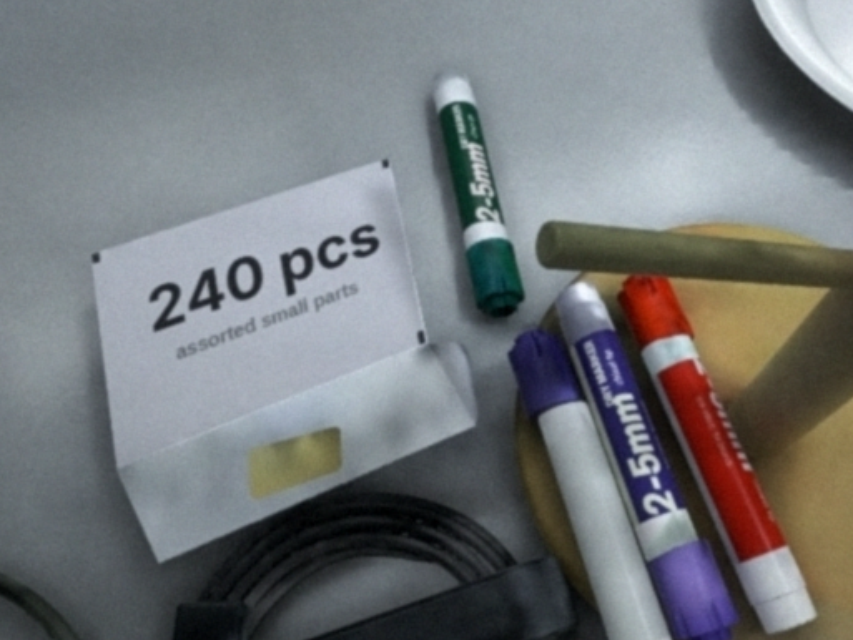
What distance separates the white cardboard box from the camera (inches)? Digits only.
10.3
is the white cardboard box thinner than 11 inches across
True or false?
True.
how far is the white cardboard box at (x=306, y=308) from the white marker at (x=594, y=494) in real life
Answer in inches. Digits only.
4.6
